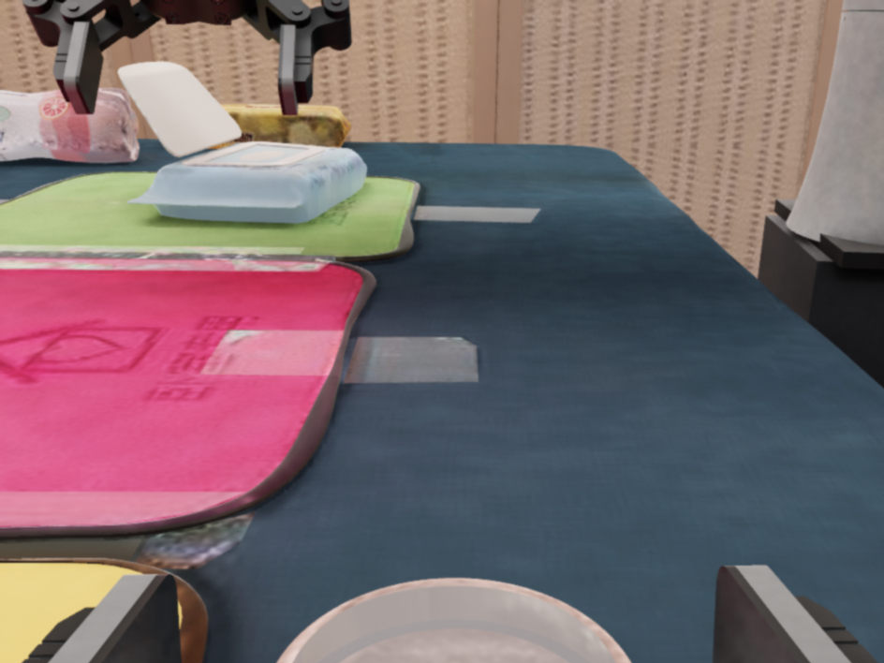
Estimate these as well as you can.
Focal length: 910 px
Lateral offset, tool tip to the spot at (x=164, y=314)? Answer in a sentence. Taken left-right from the claw, the spot at (x=164, y=314) is located 132 mm to the left.
How much should the hand move in the plane at right angles to the fingers to point right at the spot at (x=73, y=362)? Answer in a sentence. The gripper is lined up with the spot at (x=73, y=362) once it moves 149 mm to the left and 2 mm up.
Compute the up-down displacement of the spot at (x=164, y=314) from the gripper's pointing axis in the gripper frame. Answer in a sentence. In the gripper's frame, the spot at (x=164, y=314) sits relative to its pointing line, up or down, at 13 mm up.
